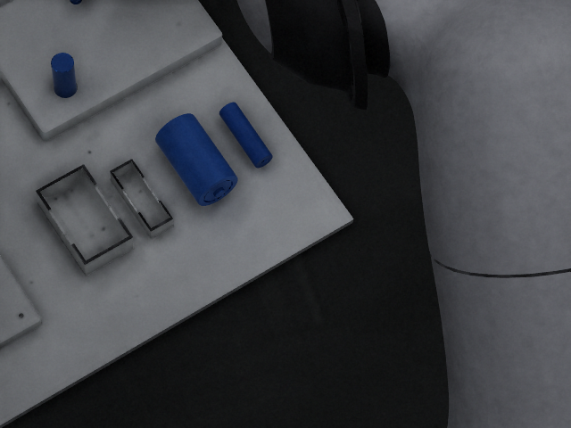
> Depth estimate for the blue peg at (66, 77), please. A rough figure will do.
1.4 m
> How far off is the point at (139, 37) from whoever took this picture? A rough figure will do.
1.4 m
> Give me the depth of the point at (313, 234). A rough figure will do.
1.4 m
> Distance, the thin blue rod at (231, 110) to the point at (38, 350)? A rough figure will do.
0.2 m
